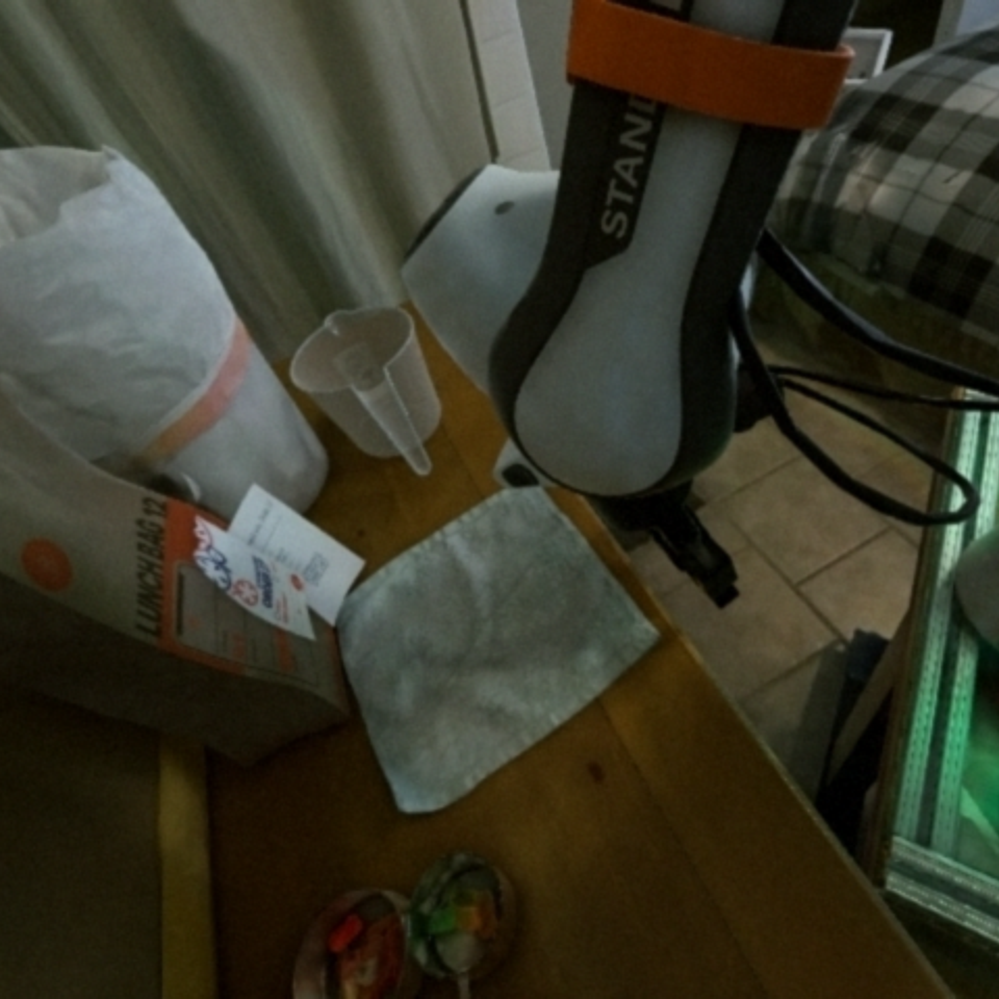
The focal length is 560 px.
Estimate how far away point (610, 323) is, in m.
0.175
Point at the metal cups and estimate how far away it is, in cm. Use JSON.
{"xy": [421, 948], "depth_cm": 33.8}
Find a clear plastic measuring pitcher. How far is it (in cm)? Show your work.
Pixel: (379, 394)
Edge pixels: (324, 323), (434, 429)
Size in the image = √((434 − 324)² + (429 − 323)²) = 153 px
Actual size ≈ 16.2 cm
Depth = focal length × actual size ÷ size in the image = 560 × 16.2 ÷ 153 = 59.3 cm
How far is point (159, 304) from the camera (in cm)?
41.8
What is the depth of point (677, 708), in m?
0.409
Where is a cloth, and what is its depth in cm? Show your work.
Pixel: (429, 664)
Edge pixels: (366, 723), (595, 554)
Size in the image = √((595 − 366)² + (723 − 554)²) = 285 px
Actual size ≈ 23.2 cm
Depth = focal length × actual size ÷ size in the image = 560 × 23.2 ÷ 285 = 45.6 cm
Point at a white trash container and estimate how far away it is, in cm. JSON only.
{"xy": [38, 313], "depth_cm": 35.6}
